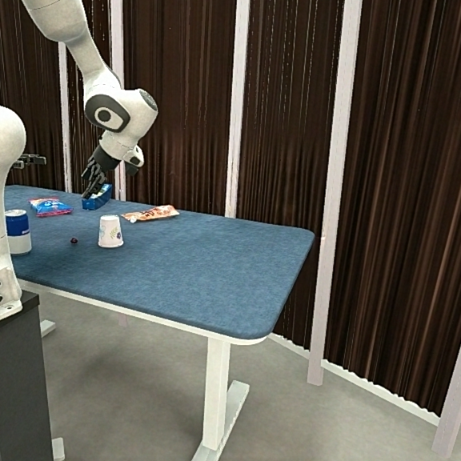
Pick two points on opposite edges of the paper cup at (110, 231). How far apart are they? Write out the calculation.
Real size ≈ 9.6 cm
Endpoints: (110, 215), (110, 247)
Apparent size = 247 − 215 = 32 px
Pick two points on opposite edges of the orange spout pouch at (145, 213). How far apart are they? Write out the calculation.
Real size ≈ 19.9 cm
Endpoints: (121, 215), (175, 211)
Apparent size = √((175 − 121)² + (215 − 211)²) = 54 px
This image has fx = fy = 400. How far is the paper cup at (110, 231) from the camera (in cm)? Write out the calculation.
Distance from the camera = focal length × real size / apparent size = 400 × 9.6 / 32 = 120.0 cm
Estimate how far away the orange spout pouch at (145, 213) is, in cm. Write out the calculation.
Distance from the camera = focal length × real size / apparent size = 400 × 19.9 / 54 = 147.4 cm
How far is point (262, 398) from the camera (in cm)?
159.4
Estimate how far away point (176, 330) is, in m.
2.047
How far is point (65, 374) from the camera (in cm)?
170.9
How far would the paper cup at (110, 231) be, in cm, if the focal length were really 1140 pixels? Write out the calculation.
Distance from the camera = focal length × real size / apparent size = 1140 × 9.6 / 32 = 342.0 cm
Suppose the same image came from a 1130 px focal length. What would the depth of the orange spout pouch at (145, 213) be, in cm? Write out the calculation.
Distance from the camera = focal length × real size / apparent size = 1130 × 19.9 / 54 = 416.4 cm
